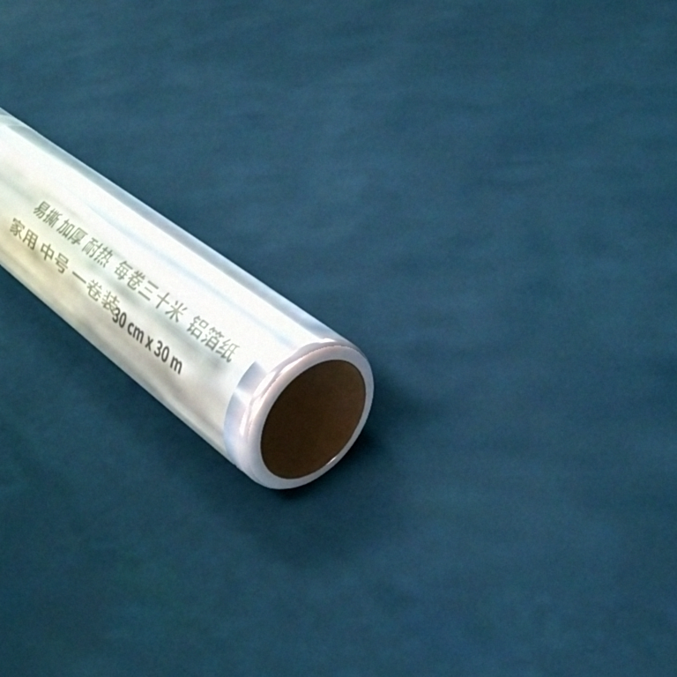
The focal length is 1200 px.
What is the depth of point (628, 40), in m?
0.413
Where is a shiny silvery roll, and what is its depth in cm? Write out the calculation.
Position in the image: (312, 395)
Endpoints: (116, 364), (200, 240)
Apparent span = sqrt((200 - 116)^2 + (364 - 240)^2) = 150 px
Physical span: about 3.8 cm
Distance from the camera = focal length * physical span / apparent span = 1200 * 3.8 / 150 = 30.4 cm
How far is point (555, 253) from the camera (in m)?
0.333
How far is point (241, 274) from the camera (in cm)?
29.2
